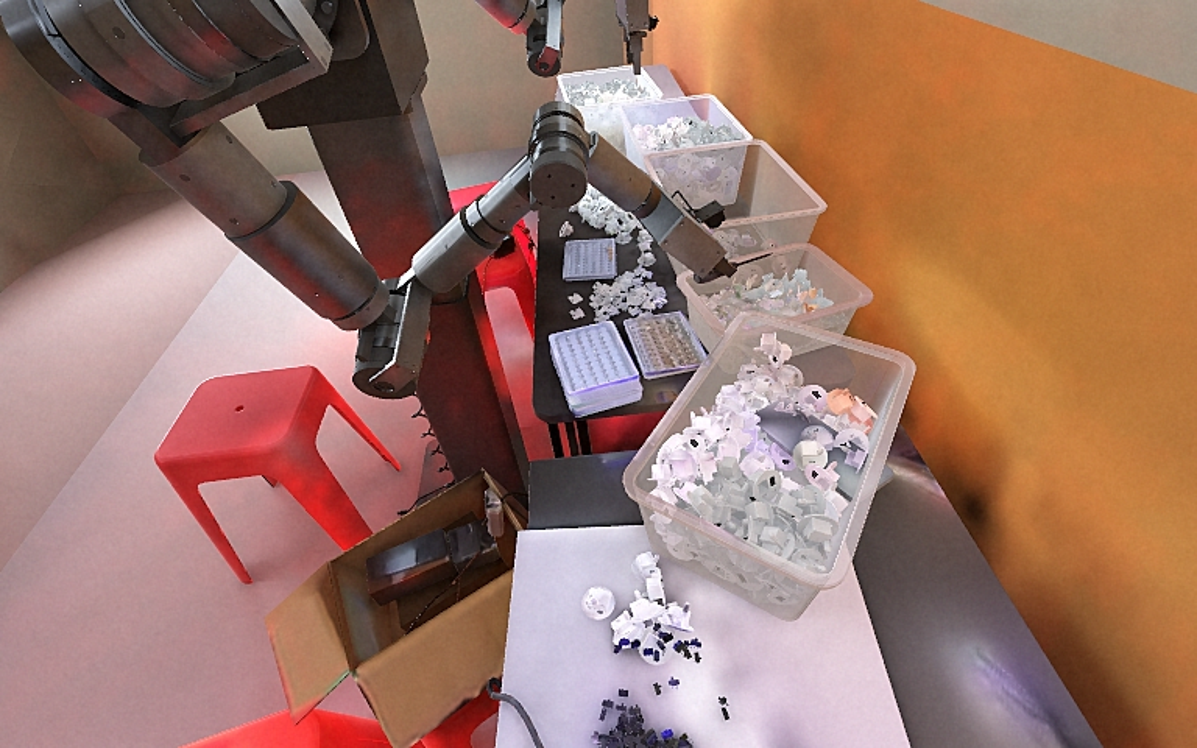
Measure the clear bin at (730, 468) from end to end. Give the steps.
Real span: about 31.0 cm
Endpoints: (715, 584), (803, 324)
Span in pixels = sqrt((803 - 715)^2 + (584 - 324)^2) = 274 px
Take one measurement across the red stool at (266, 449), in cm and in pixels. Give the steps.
Real span: about 46.6 cm
Endpoints: (214, 377), (328, 535)
Span in pixels = sqrt((328 - 214)^2 + (535 - 377)^2) = 195 px
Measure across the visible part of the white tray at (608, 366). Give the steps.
Real span: about 9.8 cm
Endpoints: (558, 366), (626, 348)
Span in pixels = sqrt((626 - 558)^2 + (366 - 348)^2) = 70 px
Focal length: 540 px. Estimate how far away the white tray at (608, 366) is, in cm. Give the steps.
Depth = focal length * real span / span in pixels = 540 * 9.8 / 70 = 75.6 cm
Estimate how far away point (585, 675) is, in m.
0.50
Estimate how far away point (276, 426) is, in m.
1.17
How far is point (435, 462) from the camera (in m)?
1.59
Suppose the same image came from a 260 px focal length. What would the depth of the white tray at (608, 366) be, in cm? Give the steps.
Depth = focal length * real span / span in pixels = 260 * 9.8 / 70 = 36.4 cm
